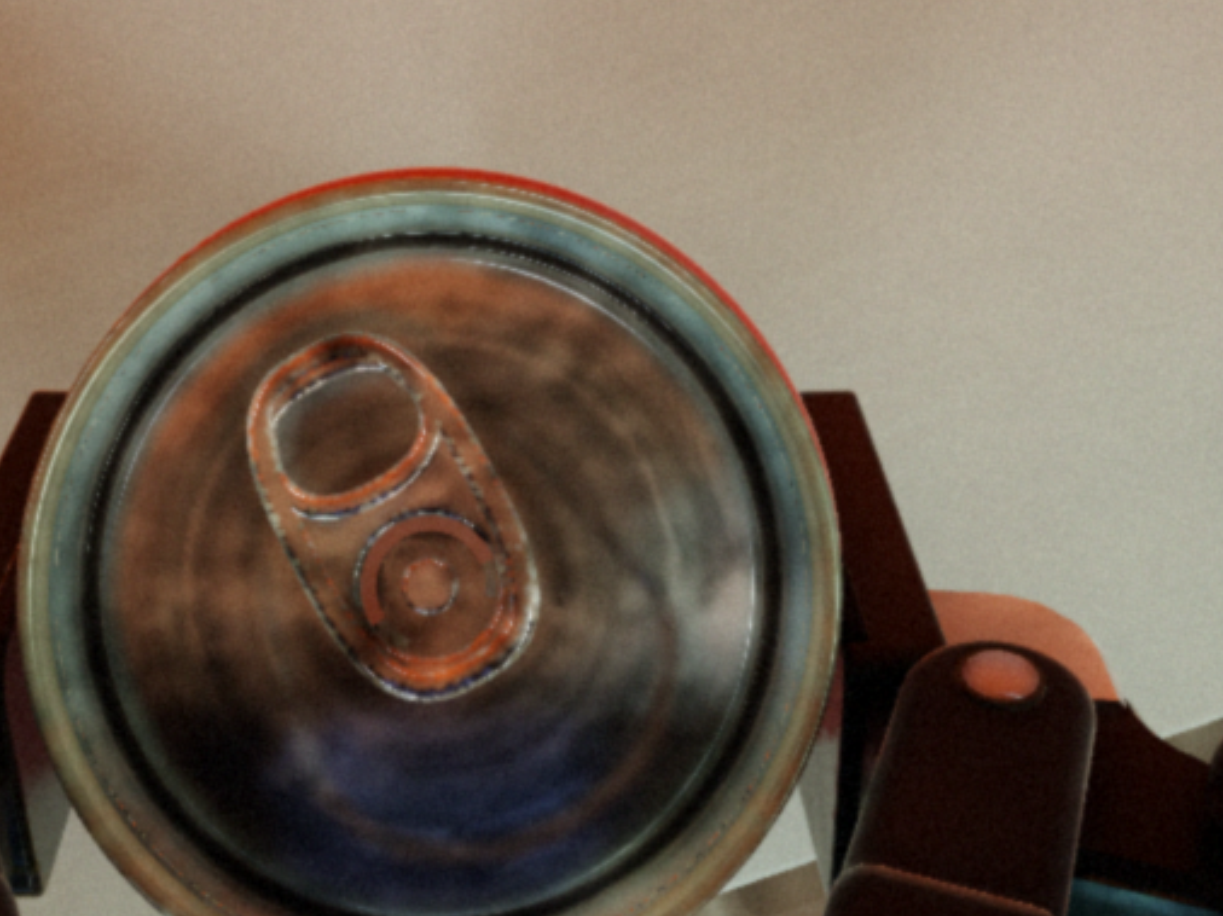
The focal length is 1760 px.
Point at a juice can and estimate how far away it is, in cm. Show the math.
Location: (303, 653)
Edges: (19, 551), (841, 551)
Size in the image = 841 - 19 = 822 px
True size ≈ 5.3 cm
Distance = focal length × true size / size in the image = 1760 × 5.3 / 822 = 11.3 cm
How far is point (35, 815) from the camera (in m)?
0.121
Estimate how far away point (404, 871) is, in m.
0.114
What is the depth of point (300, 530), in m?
0.113
